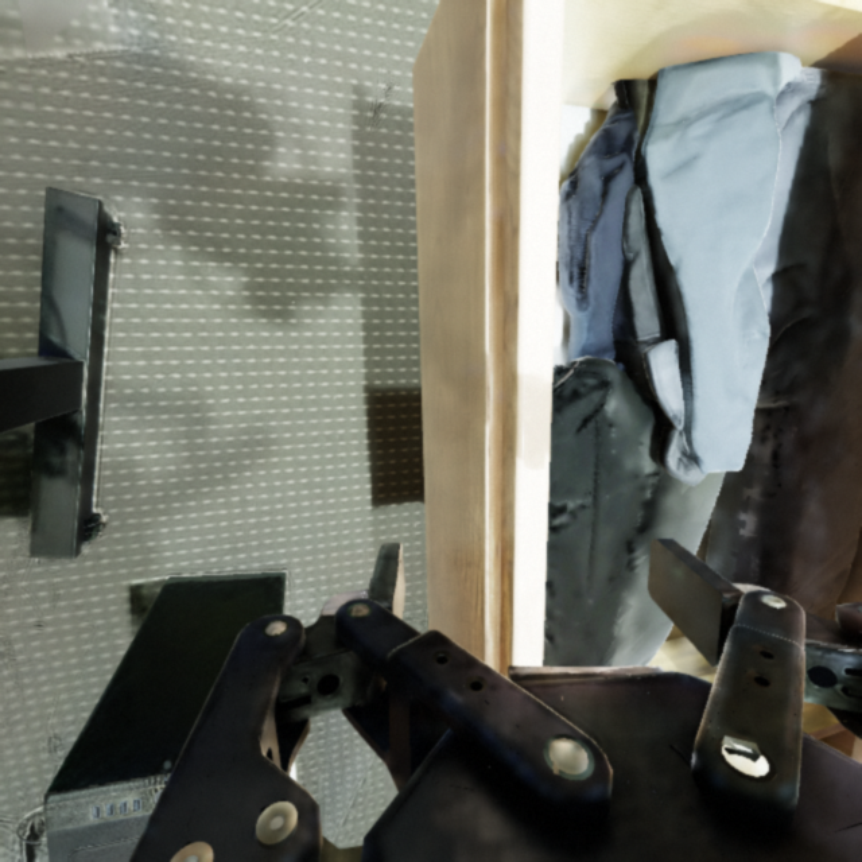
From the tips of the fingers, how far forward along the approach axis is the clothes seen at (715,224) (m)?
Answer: Approx. 0.192 meters.
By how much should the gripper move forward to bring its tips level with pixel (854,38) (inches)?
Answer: Around 7.9 inches to go.
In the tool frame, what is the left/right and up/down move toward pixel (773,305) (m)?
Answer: It's 0.256 meters to the right and 0.105 meters up in the gripper's frame.
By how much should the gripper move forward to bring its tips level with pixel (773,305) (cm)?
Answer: Looks like 23.5 centimeters.
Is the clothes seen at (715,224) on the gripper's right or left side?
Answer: Right, I think.
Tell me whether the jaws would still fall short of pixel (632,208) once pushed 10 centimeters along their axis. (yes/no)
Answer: yes
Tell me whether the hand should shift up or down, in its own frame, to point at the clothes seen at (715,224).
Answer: Move up.
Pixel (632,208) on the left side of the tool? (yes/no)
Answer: no
